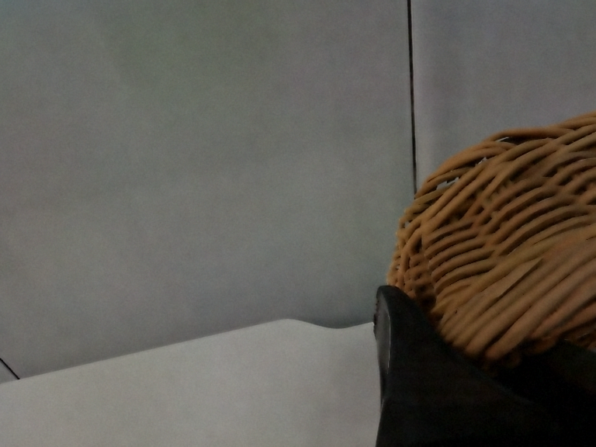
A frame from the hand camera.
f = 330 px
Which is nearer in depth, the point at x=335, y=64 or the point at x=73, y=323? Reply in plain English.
That's the point at x=335, y=64.

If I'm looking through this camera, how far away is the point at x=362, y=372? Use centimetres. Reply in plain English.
Approximately 25.1 cm.

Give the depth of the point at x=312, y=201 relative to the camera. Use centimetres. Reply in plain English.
Approximately 27.1 cm.

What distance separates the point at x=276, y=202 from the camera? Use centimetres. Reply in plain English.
Close to 26.7 cm.

